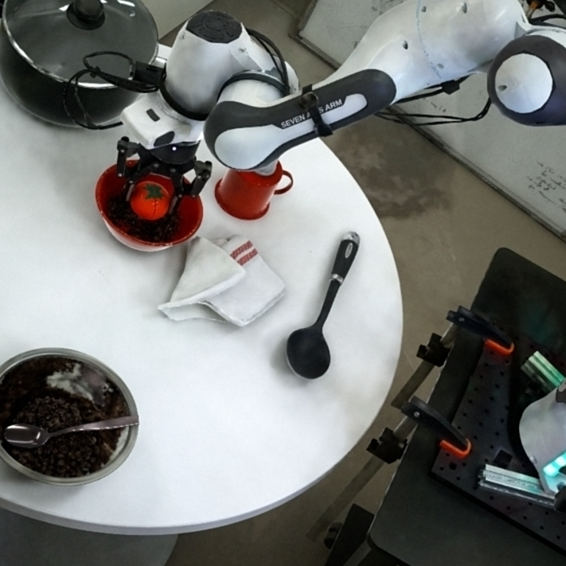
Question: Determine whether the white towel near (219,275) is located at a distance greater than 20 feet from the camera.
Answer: No

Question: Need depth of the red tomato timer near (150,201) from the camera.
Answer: 6.5 feet

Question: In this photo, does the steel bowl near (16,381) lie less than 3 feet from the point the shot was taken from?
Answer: No

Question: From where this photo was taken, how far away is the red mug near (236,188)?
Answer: 6.8 feet

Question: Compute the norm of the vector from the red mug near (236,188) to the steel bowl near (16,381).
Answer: 1.7 feet

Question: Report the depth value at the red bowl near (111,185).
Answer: 6.7 feet

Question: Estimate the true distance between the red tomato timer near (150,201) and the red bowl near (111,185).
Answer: 0.3 feet

